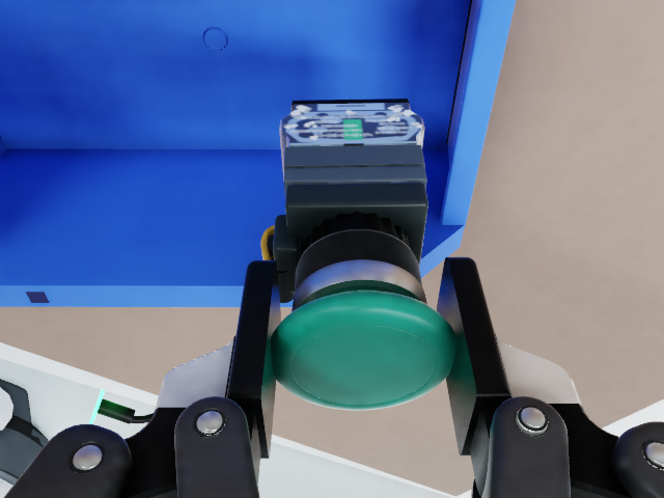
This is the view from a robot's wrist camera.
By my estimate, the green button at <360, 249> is 5 in from the camera.
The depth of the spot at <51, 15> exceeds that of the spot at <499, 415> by 4 in.
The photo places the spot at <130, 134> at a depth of 9 in.
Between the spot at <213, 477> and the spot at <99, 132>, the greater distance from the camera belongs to the spot at <99, 132>.
